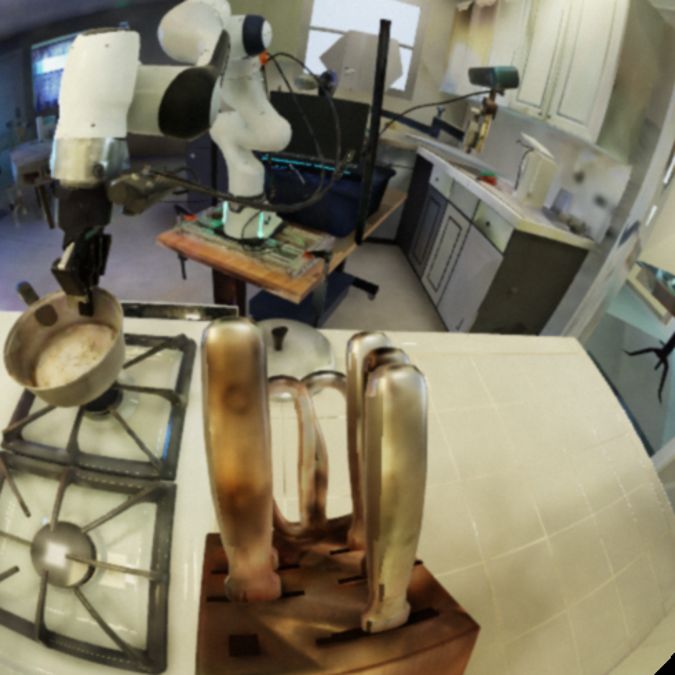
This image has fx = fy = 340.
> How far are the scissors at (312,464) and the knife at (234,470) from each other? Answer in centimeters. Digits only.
7.0
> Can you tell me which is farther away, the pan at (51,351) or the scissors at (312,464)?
pan
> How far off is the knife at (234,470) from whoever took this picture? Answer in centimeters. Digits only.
11.4
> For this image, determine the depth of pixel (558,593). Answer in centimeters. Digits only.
28.1
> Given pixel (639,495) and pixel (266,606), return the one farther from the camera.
pixel (639,495)
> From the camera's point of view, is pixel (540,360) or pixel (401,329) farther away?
pixel (401,329)
